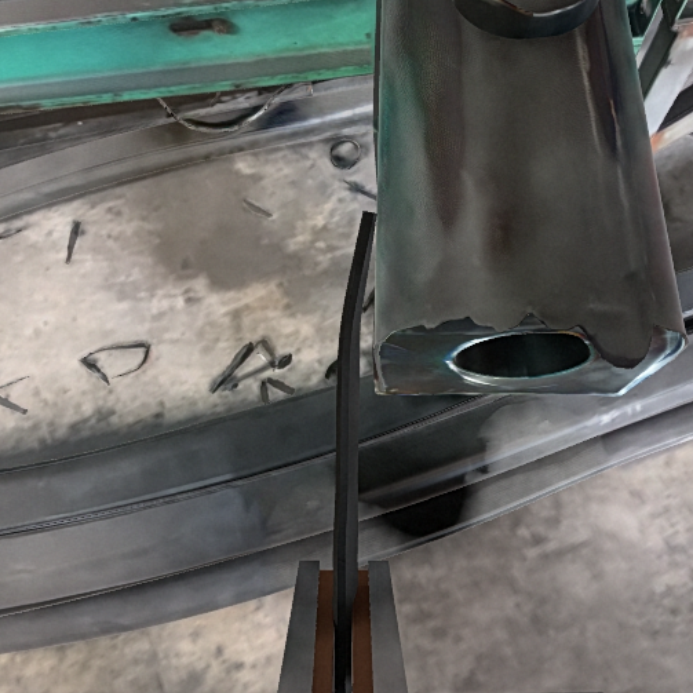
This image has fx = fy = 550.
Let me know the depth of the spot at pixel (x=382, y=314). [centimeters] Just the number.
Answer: 26.6
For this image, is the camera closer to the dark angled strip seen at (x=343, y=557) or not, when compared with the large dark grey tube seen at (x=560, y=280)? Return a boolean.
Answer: true
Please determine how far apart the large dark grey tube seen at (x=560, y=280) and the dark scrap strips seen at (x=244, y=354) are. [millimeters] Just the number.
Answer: 1007
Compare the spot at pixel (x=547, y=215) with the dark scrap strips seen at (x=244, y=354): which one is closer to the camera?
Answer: spot at pixel (x=547, y=215)
